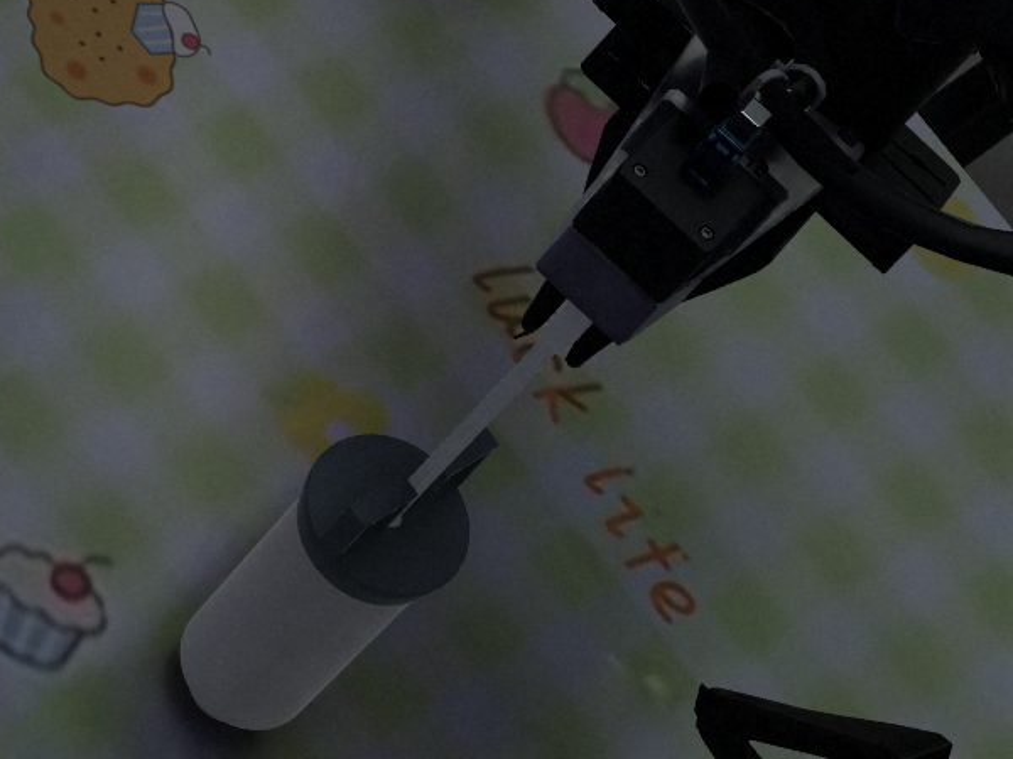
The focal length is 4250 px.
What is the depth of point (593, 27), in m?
1.522
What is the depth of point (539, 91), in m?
1.496
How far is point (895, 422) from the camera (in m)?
1.488
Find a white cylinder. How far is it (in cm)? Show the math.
Location: (331, 584)
Edges: (327, 447), (455, 575)
Size in pixels = sqrt((455 - 327)^2 + (575 - 447)^2) = 181 px
True size: about 5.2 cm
Distance from the camera = focal length * true size / size in pixels = 4250 * 5.2 / 181 = 122.1 cm
